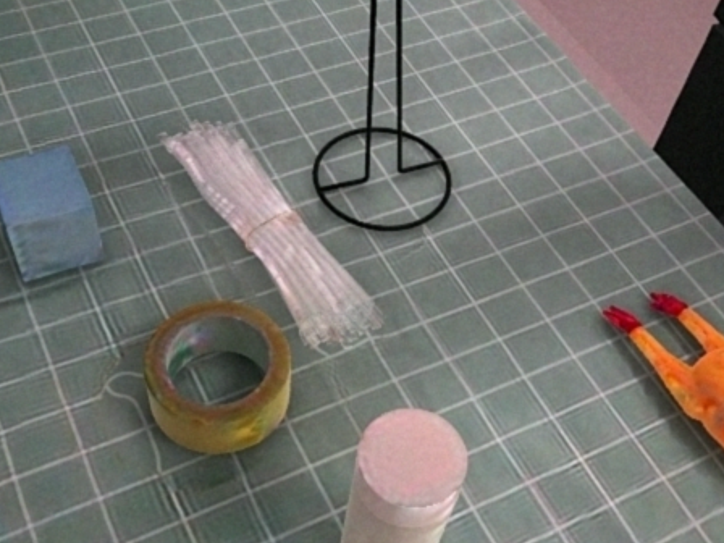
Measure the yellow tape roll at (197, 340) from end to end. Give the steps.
Real span ≈ 11.4 cm
Edges: (217, 300), (217, 454)
Span in the image = 454 − 300 = 154 px
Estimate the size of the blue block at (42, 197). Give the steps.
Real span ≈ 9.6 cm
Edges: (28, 155), (66, 269)
Span in the image = √((66 − 28)² + (269 − 155)²) = 120 px
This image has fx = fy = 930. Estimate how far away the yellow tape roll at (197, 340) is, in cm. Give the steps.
Depth = focal length × real span ÷ span in the image = 930 × 11.4 ÷ 154 = 68.8 cm
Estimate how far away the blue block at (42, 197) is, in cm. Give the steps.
Depth = focal length × real span ÷ span in the image = 930 × 9.6 ÷ 120 = 74.4 cm
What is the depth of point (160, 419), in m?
0.667
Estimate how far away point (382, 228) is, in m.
0.810
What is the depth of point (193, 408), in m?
0.643
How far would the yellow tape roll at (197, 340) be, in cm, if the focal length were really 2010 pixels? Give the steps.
Depth = focal length × real span ÷ span in the image = 2010 × 11.4 ÷ 154 = 148.8 cm
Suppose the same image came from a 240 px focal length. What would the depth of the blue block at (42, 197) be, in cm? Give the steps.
Depth = focal length × real span ÷ span in the image = 240 × 9.6 ÷ 120 = 19.2 cm
